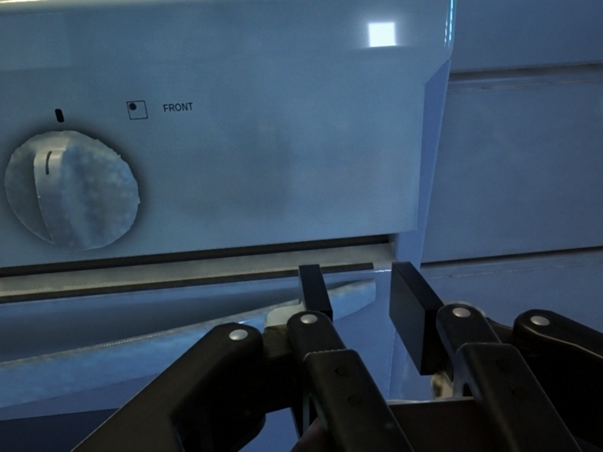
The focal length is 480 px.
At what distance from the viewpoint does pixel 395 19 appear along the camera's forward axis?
207mm

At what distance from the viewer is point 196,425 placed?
3.86 inches

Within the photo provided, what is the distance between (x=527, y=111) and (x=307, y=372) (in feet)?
0.846

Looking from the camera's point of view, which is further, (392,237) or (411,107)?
(392,237)

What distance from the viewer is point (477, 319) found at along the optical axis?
0.125 meters

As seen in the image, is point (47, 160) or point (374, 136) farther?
point (374, 136)

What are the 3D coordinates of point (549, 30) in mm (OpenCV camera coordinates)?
(132, -104, 257)

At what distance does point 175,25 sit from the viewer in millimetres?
201

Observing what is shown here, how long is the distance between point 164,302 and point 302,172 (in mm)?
116

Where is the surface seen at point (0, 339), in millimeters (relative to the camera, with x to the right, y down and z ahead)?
(-177, 67, 286)

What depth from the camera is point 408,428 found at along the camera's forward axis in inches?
3.55

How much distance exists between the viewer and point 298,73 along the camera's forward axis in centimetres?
21.4

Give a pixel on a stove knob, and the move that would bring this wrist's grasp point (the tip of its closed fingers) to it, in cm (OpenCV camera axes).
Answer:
(79, 202), offset (-11.6, -3.2, 3.8)

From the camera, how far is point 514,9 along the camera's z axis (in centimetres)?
24.9

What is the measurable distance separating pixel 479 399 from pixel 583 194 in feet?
0.990

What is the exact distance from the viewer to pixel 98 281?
28.0 centimetres

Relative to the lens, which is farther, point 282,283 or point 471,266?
point 471,266

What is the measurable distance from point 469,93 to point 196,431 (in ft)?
0.819
